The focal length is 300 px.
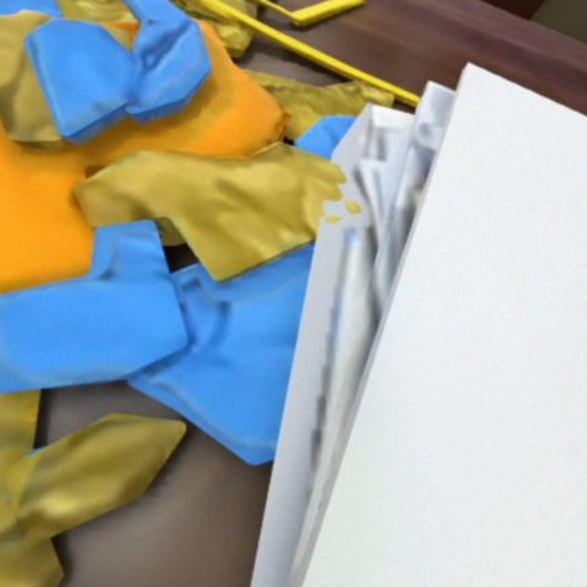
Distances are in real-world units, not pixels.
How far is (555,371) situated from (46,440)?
0.111 metres

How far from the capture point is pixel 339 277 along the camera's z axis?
85mm

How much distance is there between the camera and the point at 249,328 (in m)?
0.079

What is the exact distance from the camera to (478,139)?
0.294 ft

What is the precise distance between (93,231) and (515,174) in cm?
11.8

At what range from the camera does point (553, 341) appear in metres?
0.065

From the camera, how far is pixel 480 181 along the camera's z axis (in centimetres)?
8.1

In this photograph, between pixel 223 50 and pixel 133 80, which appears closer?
pixel 133 80

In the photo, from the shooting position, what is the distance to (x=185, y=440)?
8.0 cm

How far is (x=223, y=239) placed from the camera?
0.264 feet

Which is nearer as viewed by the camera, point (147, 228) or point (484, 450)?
point (484, 450)

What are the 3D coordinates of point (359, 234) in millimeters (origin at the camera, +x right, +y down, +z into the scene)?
(21, -19, 93)

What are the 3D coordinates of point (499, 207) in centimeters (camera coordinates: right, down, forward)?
(5.5, -2.4, 7.9)

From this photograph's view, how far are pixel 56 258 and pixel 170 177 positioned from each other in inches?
1.36

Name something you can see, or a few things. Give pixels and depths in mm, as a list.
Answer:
- straight yellow balloon (334, 65): 150 mm

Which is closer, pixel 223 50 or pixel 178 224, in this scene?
pixel 178 224

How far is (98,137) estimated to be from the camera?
0.086m

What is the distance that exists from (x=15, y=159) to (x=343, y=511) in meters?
0.108
